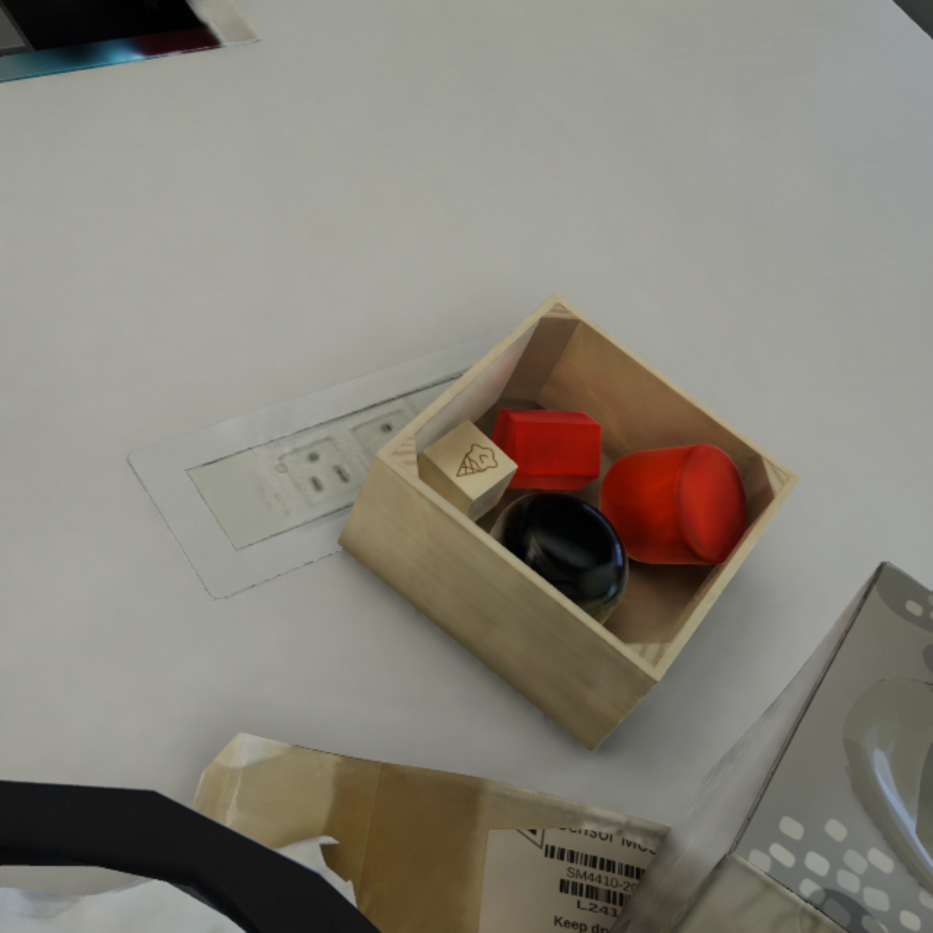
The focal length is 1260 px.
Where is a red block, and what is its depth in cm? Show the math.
Location: (561, 443)
Opposite edges: (544, 489), (547, 409)
Span in the image = sqrt((547 - 544)^2 + (489 - 409)^2) = 80 px
Actual span: about 3.5 cm
Distance from the camera = focal length * actual span / span in the image = 1260 * 3.5 / 80 = 55.1 cm
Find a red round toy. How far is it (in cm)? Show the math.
Location: (682, 510)
Opposite edges: (599, 503), (746, 503)
Span in the image = 746 - 599 = 147 px
Actual span: about 6.1 cm
Distance from the camera = focal length * actual span / span in the image = 1260 * 6.1 / 147 = 52.3 cm
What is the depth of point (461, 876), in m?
0.39
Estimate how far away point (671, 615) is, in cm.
53.6
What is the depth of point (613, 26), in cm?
80.1
